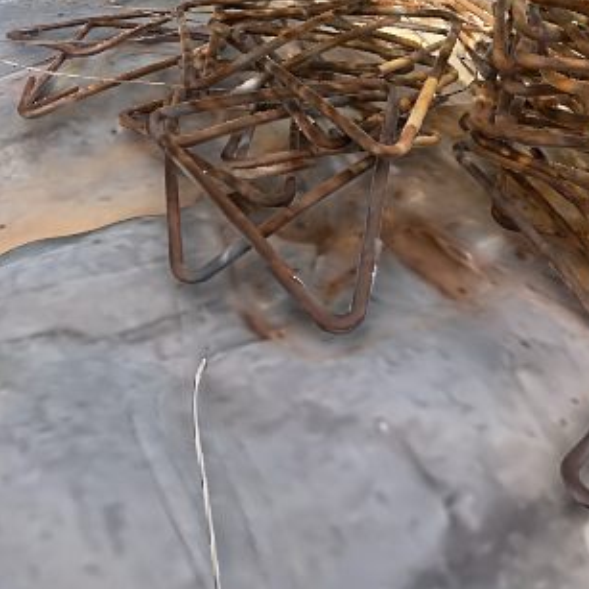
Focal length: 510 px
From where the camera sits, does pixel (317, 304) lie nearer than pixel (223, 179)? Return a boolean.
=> True
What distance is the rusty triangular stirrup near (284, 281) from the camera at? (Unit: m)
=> Approximately 0.171 m.
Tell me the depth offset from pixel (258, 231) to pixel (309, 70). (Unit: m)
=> Approximately 0.068 m.
